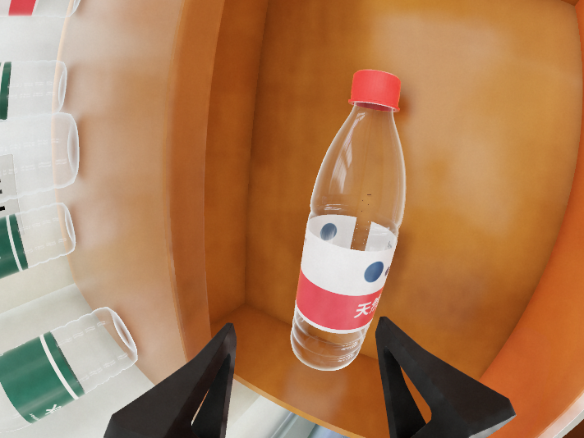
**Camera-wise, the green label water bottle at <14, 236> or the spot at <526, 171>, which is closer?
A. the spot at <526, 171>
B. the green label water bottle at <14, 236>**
A.

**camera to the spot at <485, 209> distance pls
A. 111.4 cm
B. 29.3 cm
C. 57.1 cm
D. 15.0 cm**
D.

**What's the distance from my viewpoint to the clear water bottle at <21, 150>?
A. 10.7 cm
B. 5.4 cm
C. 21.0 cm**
A.

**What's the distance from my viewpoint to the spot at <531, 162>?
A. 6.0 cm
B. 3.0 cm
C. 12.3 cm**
C.

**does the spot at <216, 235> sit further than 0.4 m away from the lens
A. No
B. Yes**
A.

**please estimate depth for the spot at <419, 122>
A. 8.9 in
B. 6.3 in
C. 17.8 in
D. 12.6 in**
B.

